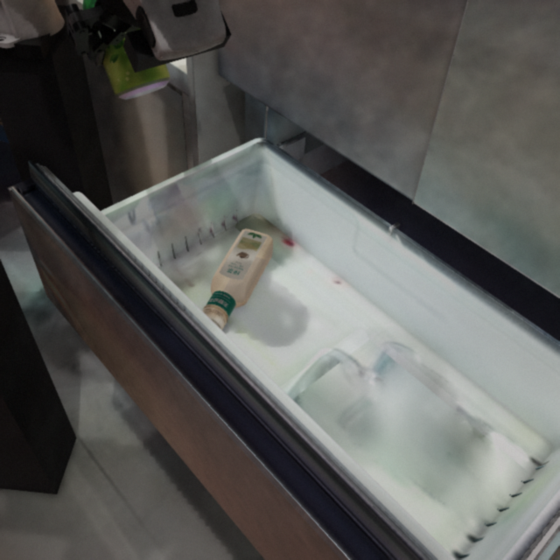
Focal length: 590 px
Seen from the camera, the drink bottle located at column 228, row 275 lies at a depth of 931 mm.
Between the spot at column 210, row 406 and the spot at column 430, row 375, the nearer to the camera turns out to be the spot at column 210, row 406.
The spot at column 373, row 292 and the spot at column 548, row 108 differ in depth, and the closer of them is the spot at column 548, row 108.
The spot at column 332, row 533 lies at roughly 539 mm from the camera.
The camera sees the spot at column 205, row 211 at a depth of 1019 mm.
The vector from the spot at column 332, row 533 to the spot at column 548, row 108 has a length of 457 mm.
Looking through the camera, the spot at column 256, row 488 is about 623 mm away.
